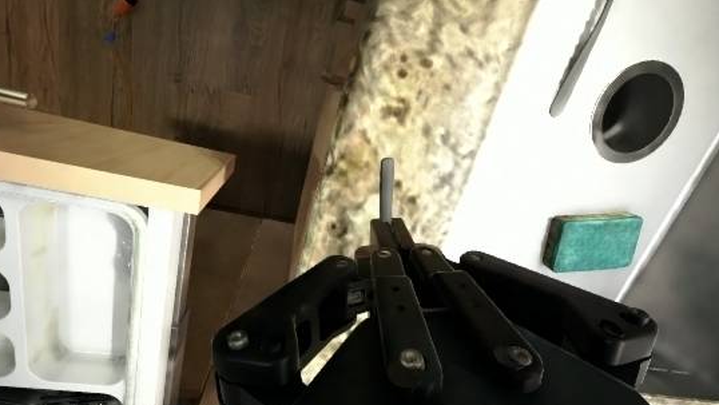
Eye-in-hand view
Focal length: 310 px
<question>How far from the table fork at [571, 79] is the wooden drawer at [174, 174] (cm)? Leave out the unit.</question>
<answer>38.9</answer>
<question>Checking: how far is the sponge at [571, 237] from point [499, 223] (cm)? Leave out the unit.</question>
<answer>8.5</answer>
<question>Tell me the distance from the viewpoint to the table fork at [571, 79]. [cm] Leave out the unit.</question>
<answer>33.4</answer>
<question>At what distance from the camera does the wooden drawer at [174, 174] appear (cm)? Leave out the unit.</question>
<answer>22.8</answer>
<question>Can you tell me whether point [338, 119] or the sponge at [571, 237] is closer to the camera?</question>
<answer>point [338, 119]</answer>
